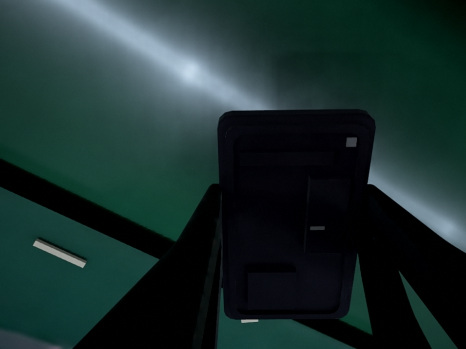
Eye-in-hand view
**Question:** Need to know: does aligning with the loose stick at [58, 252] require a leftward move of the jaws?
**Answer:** yes

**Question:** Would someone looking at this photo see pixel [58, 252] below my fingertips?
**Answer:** yes

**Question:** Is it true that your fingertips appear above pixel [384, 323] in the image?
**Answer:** yes

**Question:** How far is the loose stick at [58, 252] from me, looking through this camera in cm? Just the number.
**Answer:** 16.3

